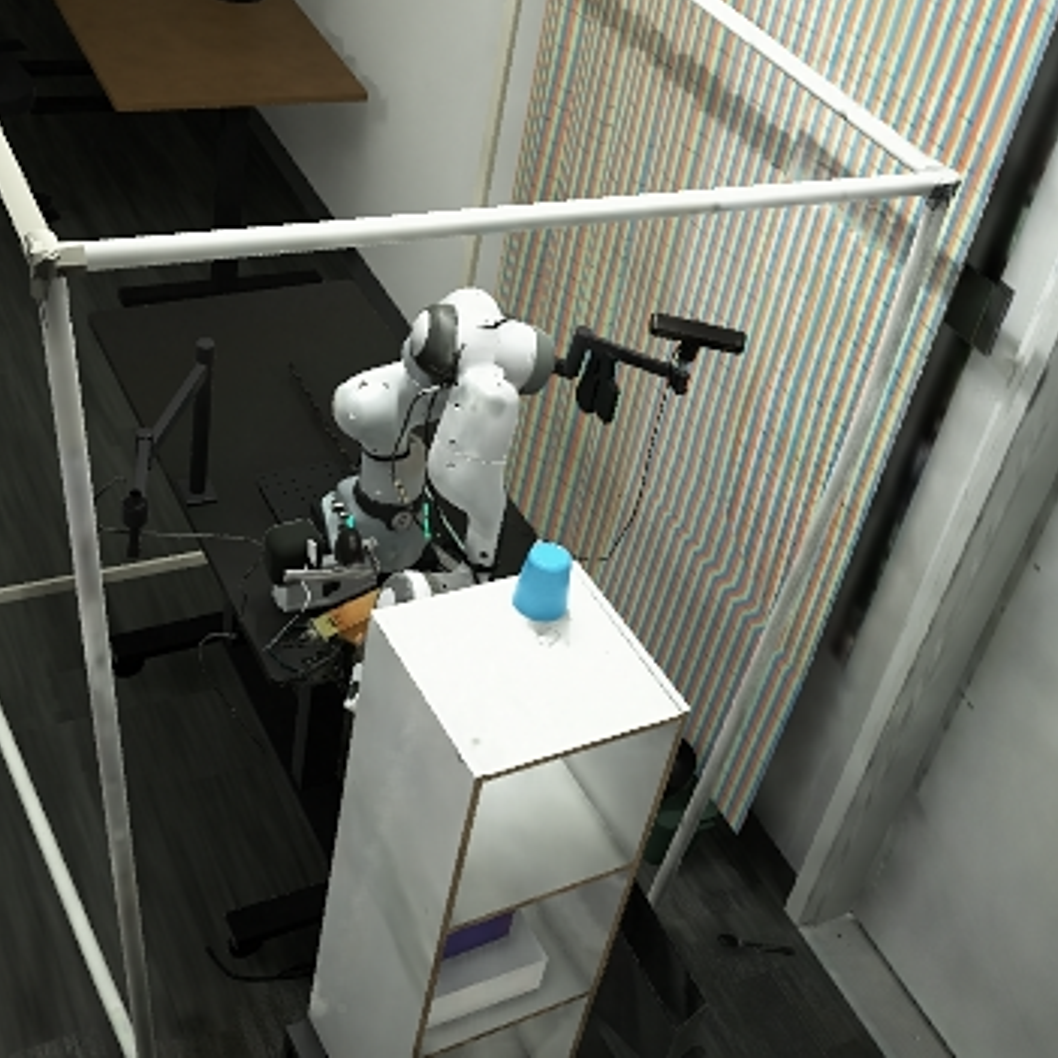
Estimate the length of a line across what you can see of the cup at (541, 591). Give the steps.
Real span ≈ 10.3 cm
Edges: (539, 620), (545, 542)
Span in the image = √((545 − 539)² + (620 − 542)²) = 78 px
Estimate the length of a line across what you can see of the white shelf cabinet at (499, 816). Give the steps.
Real span ≈ 42.7 cm
Edges: (344, 792), (647, 839)
Span in the image = √((647 − 344)² + (839 − 792)²) = 307 px
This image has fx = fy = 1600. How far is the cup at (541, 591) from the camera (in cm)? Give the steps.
Distance = focal length × real span / span in the image = 1600 × 10.3 / 78 = 211.3 cm
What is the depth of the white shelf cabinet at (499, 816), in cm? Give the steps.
Distance = focal length × real span / span in the image = 1600 × 42.7 / 307 = 222.5 cm
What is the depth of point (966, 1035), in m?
3.286
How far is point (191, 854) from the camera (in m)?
3.399
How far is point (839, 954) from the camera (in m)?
3.492
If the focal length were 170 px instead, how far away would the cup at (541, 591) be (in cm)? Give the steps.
Distance = focal length × real span / span in the image = 170 × 10.3 / 78 = 22.4 cm
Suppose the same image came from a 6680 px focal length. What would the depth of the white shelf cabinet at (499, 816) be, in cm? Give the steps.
Distance = focal length × real span / span in the image = 6680 × 42.7 / 307 = 929.1 cm
